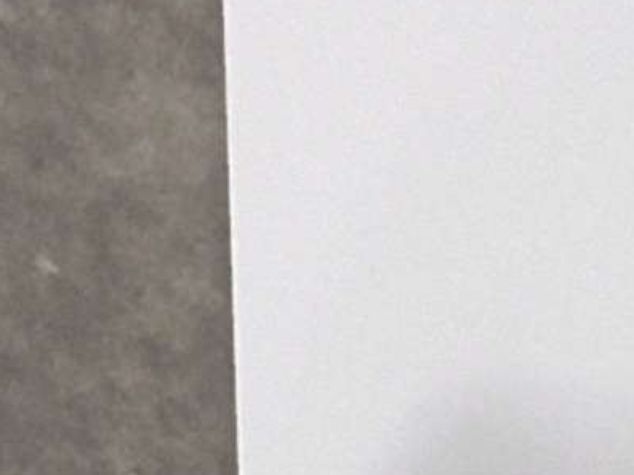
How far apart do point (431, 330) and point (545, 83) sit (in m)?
0.04

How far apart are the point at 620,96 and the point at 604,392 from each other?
0.05 metres

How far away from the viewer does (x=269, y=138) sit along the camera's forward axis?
141 millimetres

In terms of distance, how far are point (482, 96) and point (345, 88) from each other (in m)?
0.02

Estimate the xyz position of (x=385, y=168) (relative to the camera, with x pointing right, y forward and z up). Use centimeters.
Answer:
(1.1, 13.7, 1.1)

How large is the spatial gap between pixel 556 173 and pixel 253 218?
1.96 inches

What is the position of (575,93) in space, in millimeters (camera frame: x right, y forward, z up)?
(39, 128, 22)

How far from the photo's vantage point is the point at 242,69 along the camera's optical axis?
142mm

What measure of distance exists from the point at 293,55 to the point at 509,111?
0.04 meters

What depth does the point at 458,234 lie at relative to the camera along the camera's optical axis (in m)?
0.13

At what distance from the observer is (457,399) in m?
0.14

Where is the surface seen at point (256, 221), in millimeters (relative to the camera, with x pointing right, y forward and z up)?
(-10, 143, 3)

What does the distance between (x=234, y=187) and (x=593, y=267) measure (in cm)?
6.0

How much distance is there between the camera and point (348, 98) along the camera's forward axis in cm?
13.7

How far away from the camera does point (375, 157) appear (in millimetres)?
137

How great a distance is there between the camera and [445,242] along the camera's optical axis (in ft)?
0.44

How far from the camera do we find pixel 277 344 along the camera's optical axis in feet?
0.47

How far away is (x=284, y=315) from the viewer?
0.14 m
